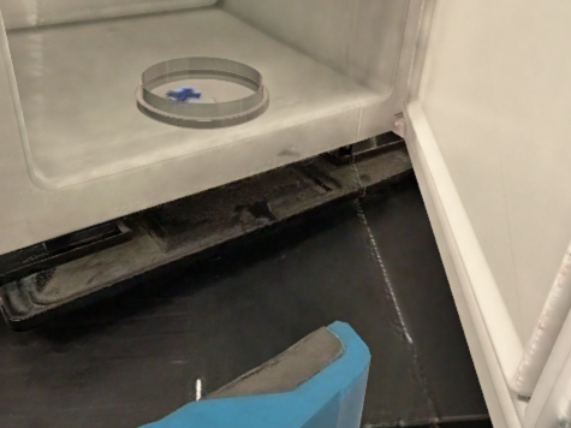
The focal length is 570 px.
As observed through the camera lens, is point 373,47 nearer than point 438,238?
No

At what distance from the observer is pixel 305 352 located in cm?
15.5

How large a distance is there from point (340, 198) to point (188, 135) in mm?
119

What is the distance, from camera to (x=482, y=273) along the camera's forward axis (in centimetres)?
25.8

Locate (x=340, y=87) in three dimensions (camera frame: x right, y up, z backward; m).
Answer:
(0.045, 0.103, -0.457)

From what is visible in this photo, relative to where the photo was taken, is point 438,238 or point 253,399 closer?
point 253,399

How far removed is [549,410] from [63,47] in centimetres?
45.6

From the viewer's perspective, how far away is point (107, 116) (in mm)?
388

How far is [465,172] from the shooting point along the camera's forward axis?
0.29m

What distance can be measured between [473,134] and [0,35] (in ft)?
0.76

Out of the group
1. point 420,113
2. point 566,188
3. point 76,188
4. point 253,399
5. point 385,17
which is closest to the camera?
point 253,399

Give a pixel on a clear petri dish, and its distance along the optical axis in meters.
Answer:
(224, 81), 0.450 meters

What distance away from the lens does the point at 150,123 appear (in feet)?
1.25

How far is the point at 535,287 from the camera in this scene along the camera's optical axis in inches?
8.24

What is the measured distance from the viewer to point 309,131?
1.359 ft

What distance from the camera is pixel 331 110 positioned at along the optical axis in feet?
1.38

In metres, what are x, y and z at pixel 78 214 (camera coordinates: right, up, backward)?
(-0.119, 0.000, -0.336)

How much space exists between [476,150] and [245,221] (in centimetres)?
18.0
